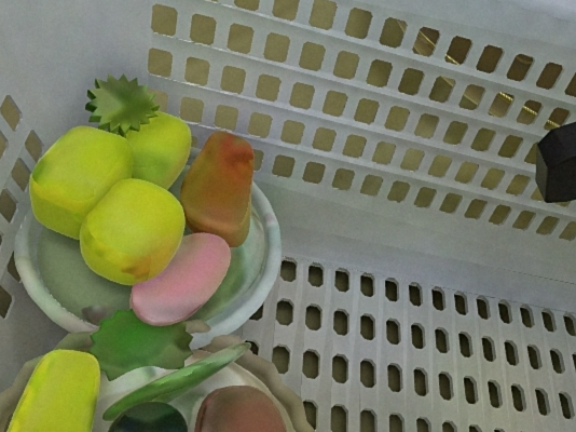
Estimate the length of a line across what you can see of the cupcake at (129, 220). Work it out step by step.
Actual size: about 6.1 cm
Endpoints: (34, 166), (266, 297)
Size in the image = sqrt((266 - 34)^2 + (297 - 166)^2) = 266 px
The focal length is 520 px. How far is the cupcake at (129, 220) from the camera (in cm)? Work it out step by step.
Distance = focal length * actual size / size in the image = 520 * 6.1 / 266 = 11.9 cm
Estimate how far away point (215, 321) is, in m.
0.130
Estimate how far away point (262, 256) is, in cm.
14.3
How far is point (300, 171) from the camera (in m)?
0.171
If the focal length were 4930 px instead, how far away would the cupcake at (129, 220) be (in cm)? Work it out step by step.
Distance = focal length * actual size / size in the image = 4930 * 6.1 / 266 = 113.1 cm
